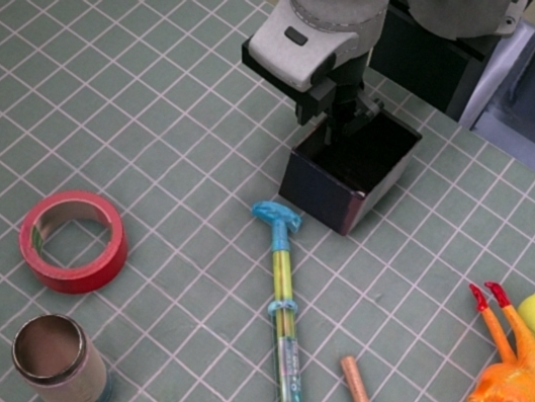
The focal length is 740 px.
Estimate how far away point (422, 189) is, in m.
0.909
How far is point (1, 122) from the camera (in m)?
0.883
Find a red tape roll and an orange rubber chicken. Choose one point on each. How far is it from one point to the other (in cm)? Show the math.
Red tape roll: pixel (82, 276), depth ≈ 76.8 cm
Orange rubber chicken: pixel (517, 400), depth ≈ 74.3 cm
Offset in the image plane ≈ 45.8 cm
Depth offset = 76.8 - 74.3 = 2.5 cm
Total distance = √(offset in the image plane² + depth offset²) = √(45.8² + 2.5²) = 45.9 cm
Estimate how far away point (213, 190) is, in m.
0.875
